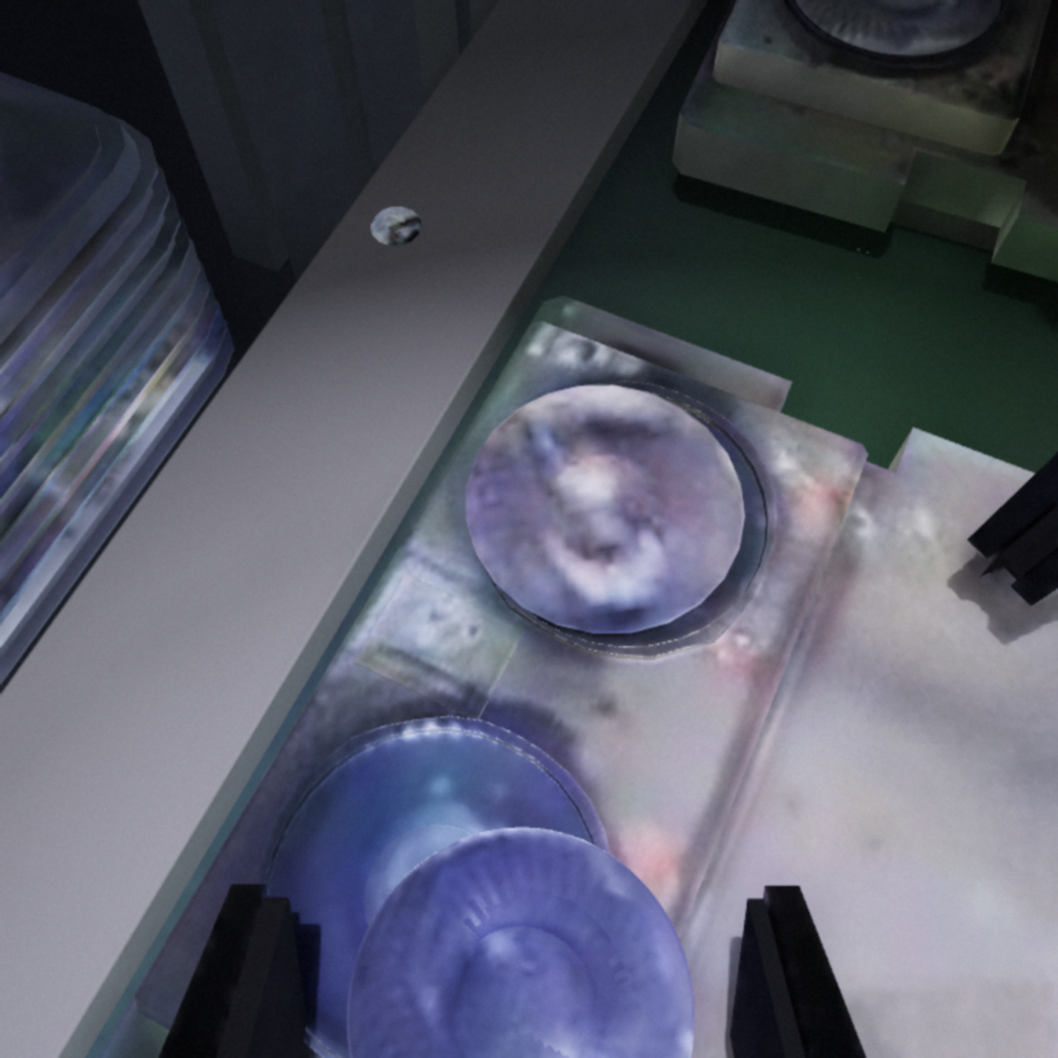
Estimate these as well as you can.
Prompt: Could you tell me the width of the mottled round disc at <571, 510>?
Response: About 4.5 centimetres

